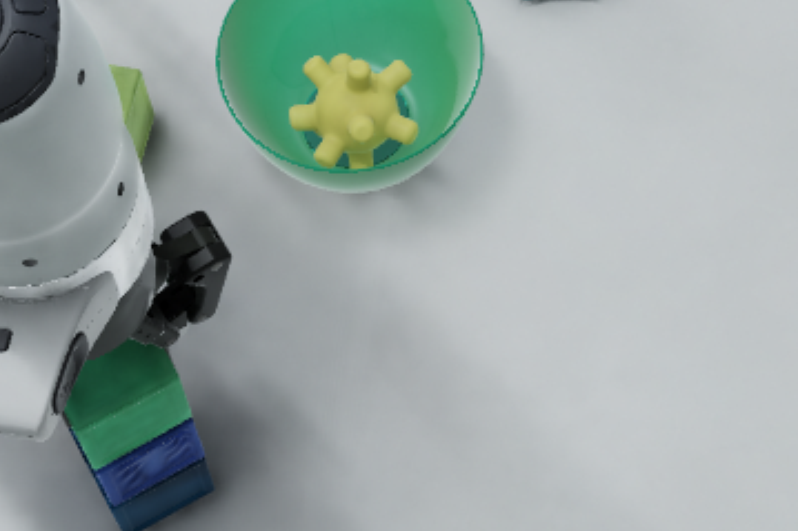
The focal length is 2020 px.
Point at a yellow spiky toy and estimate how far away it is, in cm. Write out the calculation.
Pixel: (370, 105)
Endpoints: (288, 111), (399, 111)
Size in the image = 399 - 288 = 111 px
True size ≈ 6.3 cm
Distance = focal length × true size / size in the image = 2020 × 6.3 / 111 = 114.6 cm
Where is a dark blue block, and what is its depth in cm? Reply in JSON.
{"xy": [174, 485], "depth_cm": 105.4}
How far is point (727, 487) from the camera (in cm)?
108.4
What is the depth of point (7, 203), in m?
0.697
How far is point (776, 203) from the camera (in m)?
1.166
